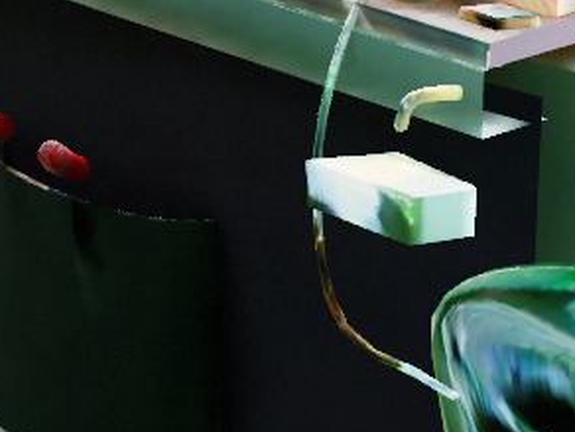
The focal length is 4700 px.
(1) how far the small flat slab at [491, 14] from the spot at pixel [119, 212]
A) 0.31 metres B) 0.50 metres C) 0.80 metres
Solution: A
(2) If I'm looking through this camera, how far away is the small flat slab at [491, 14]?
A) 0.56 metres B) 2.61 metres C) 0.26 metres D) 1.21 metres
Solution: B
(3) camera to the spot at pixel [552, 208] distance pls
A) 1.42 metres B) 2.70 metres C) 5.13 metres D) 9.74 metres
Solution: B
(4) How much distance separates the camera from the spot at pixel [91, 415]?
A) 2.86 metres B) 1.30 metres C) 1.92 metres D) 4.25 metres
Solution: A
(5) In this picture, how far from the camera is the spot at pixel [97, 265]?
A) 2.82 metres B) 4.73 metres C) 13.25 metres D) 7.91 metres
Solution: A
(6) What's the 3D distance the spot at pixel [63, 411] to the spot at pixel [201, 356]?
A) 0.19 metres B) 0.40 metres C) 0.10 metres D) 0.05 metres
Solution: C
